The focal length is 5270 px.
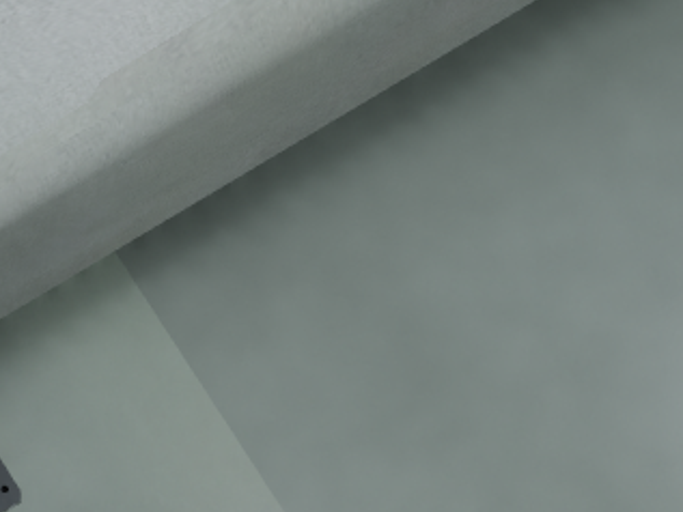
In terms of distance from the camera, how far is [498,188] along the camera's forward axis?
4.594 meters

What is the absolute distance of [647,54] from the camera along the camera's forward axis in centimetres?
465.8

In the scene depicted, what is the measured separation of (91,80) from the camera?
4.196 meters

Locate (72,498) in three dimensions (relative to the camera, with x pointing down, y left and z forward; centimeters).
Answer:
(20.5, 22.7, 444.4)

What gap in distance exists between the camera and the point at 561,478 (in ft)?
14.741

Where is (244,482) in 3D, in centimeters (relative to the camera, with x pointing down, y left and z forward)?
(19.3, 8.2, 446.4)

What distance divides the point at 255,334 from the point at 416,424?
0.159 meters

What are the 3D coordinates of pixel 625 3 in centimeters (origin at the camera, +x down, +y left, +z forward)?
(-22.4, -25.2, 467.5)

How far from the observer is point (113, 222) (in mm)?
4360

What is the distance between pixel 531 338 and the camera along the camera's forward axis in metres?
4.541

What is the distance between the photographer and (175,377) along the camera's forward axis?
14.750 feet

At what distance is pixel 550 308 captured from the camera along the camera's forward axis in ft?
14.940

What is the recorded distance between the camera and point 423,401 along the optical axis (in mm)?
4509

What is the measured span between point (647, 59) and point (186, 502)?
1.936ft

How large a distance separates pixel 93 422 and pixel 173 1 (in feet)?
1.437
